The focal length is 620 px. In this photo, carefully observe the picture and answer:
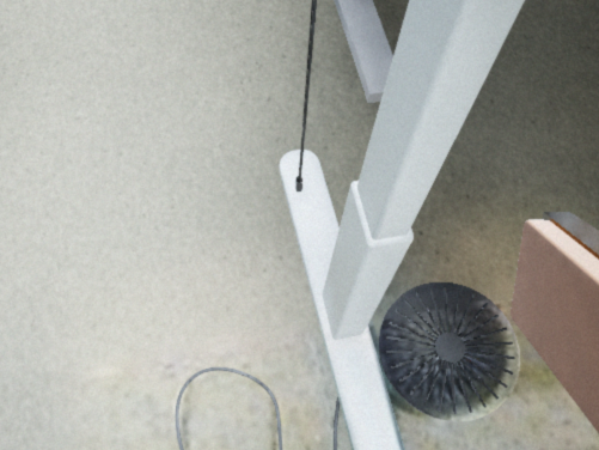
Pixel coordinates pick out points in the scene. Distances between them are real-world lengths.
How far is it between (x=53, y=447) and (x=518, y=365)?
2.329ft

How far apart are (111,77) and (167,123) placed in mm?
162

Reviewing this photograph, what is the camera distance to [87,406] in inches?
36.24

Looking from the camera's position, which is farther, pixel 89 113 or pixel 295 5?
pixel 295 5

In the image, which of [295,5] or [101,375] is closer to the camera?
[101,375]

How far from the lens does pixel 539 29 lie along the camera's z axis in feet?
4.255

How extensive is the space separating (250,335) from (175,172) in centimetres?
33.2

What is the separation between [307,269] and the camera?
39.42 inches

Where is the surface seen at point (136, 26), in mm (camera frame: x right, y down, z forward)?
(-337, -409, 1254)

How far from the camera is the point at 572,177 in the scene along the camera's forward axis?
1.140 meters

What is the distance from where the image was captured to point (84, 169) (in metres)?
1.100

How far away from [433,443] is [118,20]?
99.9 cm

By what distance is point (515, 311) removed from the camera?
0.288 ft

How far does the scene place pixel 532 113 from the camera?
1201 millimetres

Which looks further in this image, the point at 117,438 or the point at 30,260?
the point at 30,260

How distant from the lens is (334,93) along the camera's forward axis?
1200 mm

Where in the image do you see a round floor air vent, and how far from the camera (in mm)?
[446,328], 983 mm

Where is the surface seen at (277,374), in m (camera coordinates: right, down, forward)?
(-0.034, 0.231, 0.957)
